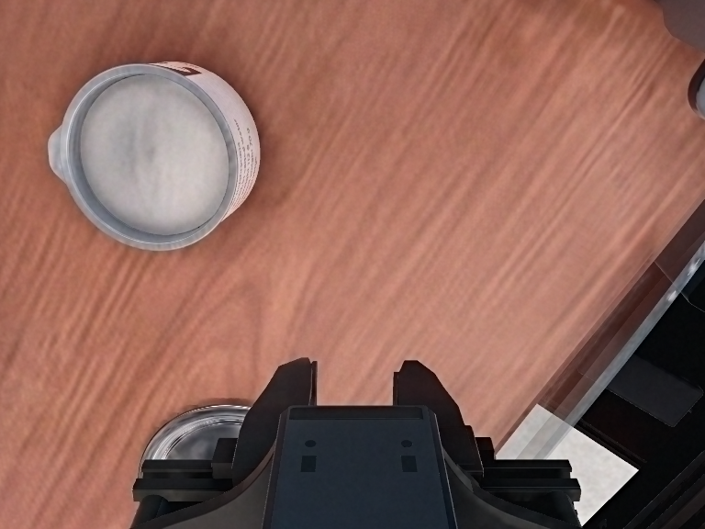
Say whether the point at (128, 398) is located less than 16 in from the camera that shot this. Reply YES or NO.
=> YES
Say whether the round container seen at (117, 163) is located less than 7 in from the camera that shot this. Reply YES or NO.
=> NO
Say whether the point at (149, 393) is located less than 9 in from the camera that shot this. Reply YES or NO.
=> NO
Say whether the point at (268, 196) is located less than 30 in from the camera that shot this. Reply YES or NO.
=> YES
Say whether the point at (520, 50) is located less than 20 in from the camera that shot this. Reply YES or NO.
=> YES
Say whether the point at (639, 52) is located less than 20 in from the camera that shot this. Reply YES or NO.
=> YES
